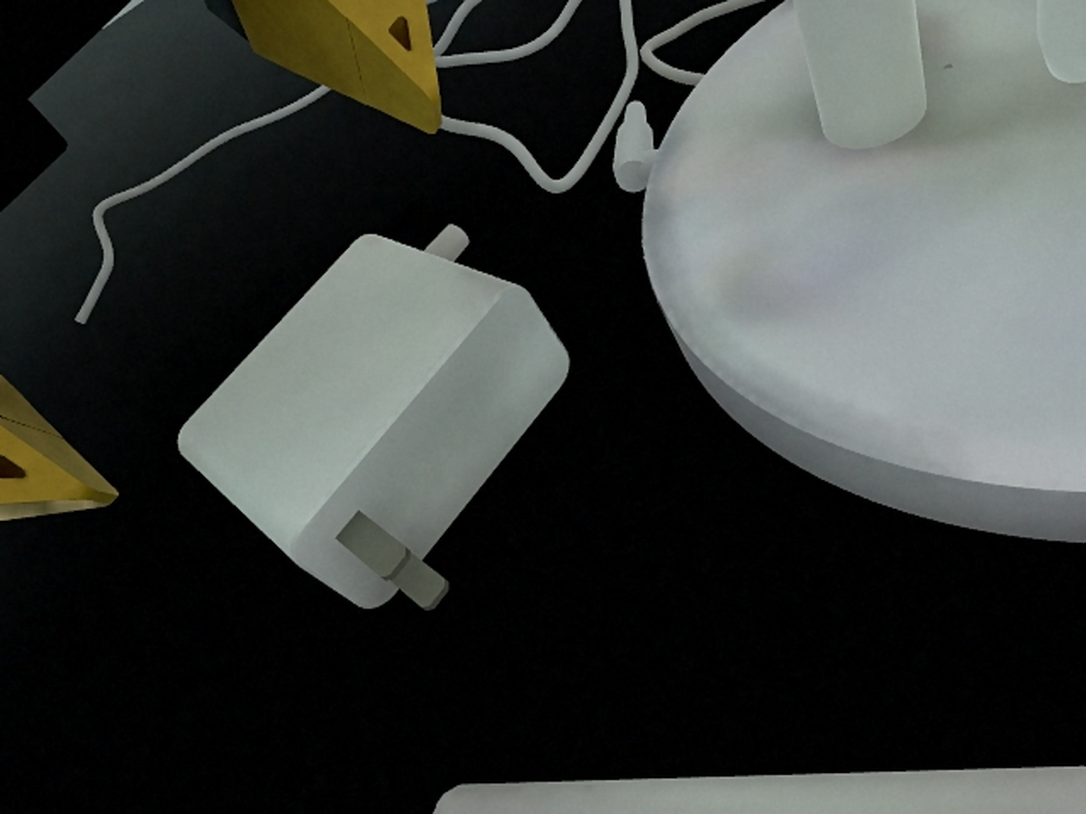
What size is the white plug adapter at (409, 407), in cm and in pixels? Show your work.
Actual size ≈ 6.4 cm
Opposite edges: (279, 547), (522, 287)
Size in the image = √((522 - 279)² + (547 - 287)²) = 356 px
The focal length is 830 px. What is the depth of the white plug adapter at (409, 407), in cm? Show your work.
Depth = focal length × actual size / size in the image = 830 × 6.4 / 356 = 14.9 cm
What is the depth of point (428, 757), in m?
0.139
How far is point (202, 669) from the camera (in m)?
0.172
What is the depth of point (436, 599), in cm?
14.5
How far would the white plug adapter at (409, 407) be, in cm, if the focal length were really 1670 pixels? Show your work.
Depth = focal length × actual size / size in the image = 1670 × 6.4 / 356 = 30.0 cm
